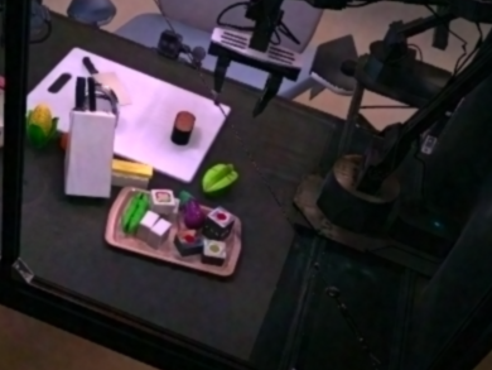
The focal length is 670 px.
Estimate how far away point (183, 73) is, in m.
1.470
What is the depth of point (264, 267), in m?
1.134
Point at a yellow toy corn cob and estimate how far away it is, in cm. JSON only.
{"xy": [37, 142], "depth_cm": 119.9}
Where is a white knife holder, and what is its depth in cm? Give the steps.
Location: (91, 150)
Opposite edges: (65, 152), (113, 156)
Size in pixels = sqrt((113 - 65)**2 + (156 - 152)**2) = 48 px
Physical size ~ 7.9 cm
Distance from the camera = focal length * physical size / size in pixels = 670 * 7.9 / 48 = 110.3 cm
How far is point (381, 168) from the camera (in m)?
1.106
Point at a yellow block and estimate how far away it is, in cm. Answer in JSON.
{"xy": [124, 168], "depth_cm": 117.4}
